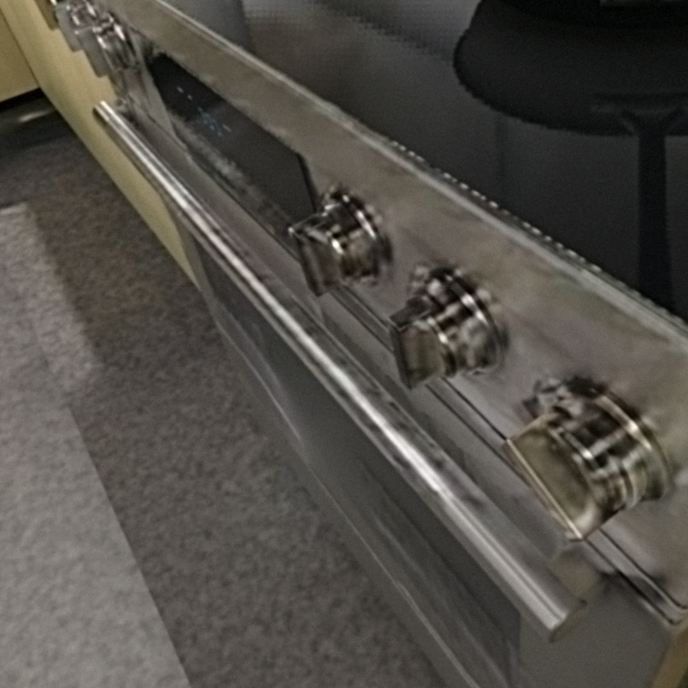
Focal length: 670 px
Could you estimate how far the point at (101, 447) is from the camera? Report lengths in cm.
Answer:
135.9 centimetres.
Please verify whether the lens is less than 10 centimetres from the range knob at (585, 476).
Answer:
No.
what is distance of the point at (623, 374) to the camera
Report lengths in cm.
Answer:
20.7 centimetres.
